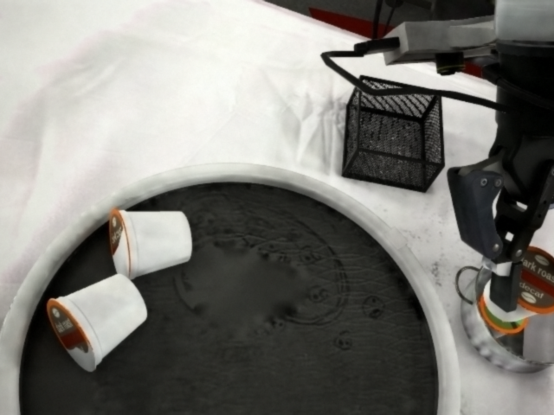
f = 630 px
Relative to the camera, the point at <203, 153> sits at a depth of 27.8 in.
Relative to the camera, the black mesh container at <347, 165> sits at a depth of 27.6 in.
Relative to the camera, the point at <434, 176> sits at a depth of 27.5 in.
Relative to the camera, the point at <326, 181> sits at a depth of 28.2 in.
